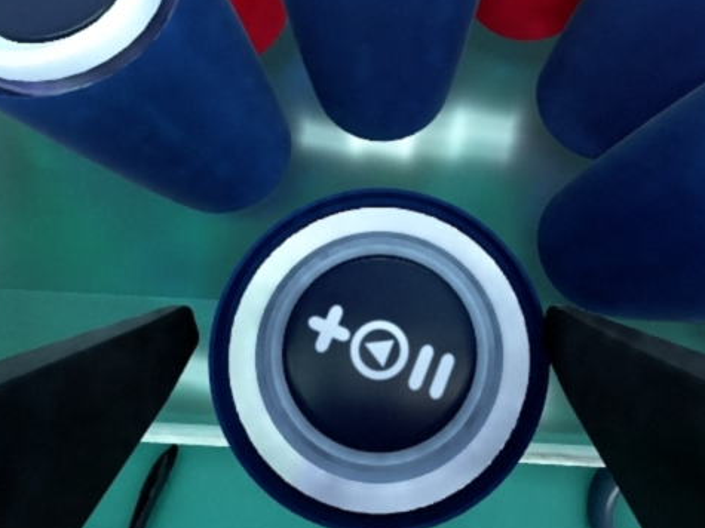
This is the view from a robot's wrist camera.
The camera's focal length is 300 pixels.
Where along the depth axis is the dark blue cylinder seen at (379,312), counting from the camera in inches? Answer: 2.8
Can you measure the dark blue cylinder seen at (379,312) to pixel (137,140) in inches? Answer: 4.1
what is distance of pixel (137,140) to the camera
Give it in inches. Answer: 4.5
